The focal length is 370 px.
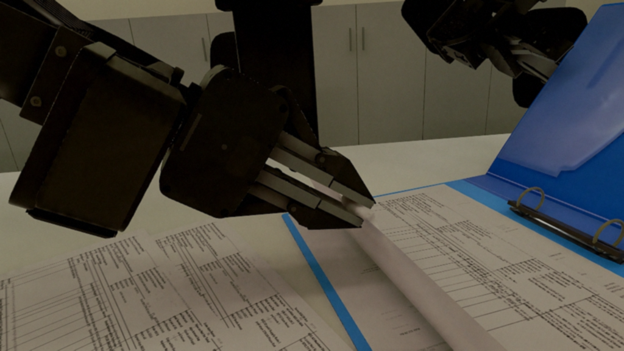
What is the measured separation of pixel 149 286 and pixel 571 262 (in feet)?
1.167

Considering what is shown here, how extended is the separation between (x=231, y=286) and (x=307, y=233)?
10.2cm

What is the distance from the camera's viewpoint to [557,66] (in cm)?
49.4

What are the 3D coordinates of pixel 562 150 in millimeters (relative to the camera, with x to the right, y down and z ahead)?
(292, -30, 434)

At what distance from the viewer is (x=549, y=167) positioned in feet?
1.433

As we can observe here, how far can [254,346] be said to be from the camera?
247 millimetres

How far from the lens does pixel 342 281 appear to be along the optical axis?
11.95 inches

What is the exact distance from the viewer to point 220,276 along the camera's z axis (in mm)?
323

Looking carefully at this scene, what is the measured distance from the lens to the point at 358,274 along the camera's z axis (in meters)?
0.311

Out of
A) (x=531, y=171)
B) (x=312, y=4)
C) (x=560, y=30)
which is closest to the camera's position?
(x=531, y=171)

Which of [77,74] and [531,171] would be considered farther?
[531,171]

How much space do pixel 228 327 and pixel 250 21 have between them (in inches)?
23.17

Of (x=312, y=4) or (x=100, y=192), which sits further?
(x=312, y=4)

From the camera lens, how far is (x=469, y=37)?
1.862 ft

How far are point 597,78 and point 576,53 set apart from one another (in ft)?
0.189

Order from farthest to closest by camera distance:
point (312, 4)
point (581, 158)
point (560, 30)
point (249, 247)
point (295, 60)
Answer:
point (560, 30)
point (295, 60)
point (312, 4)
point (581, 158)
point (249, 247)

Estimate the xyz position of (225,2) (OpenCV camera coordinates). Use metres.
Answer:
(-0.148, -0.298, 0.637)

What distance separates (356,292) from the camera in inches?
11.42

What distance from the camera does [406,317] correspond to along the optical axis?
26.1 cm

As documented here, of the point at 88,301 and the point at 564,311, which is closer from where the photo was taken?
the point at 564,311

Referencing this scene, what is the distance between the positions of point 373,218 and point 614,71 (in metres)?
0.382

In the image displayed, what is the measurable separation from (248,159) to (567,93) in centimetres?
44.6

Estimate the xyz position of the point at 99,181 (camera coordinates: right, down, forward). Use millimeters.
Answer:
(-55, 2, 96)
